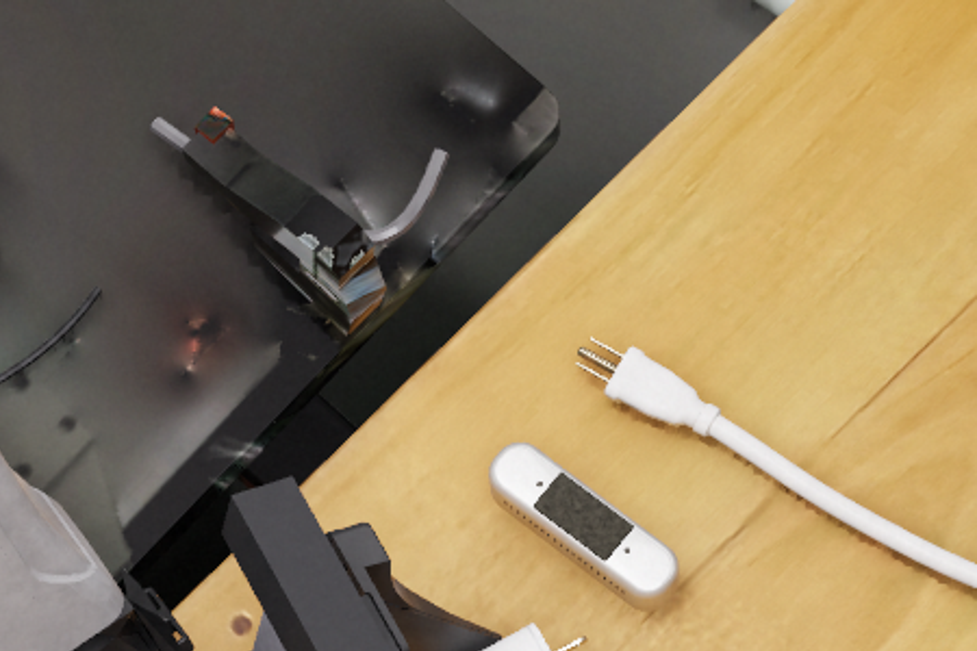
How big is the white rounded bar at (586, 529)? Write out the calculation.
Actual size: about 9.2 cm
Opposite edges: (493, 459), (673, 594)
Size in the image = sqrt((673 - 493)^2 + (594 - 459)^2) = 225 px
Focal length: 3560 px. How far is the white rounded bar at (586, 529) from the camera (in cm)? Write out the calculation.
Distance from the camera = focal length * actual size / size in the image = 3560 * 9.2 / 225 = 145.6 cm
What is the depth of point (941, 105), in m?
1.50
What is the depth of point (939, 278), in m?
1.48
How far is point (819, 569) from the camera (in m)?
1.45
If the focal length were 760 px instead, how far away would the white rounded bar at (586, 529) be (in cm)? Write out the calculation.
Distance from the camera = focal length * actual size / size in the image = 760 * 9.2 / 225 = 31.1 cm
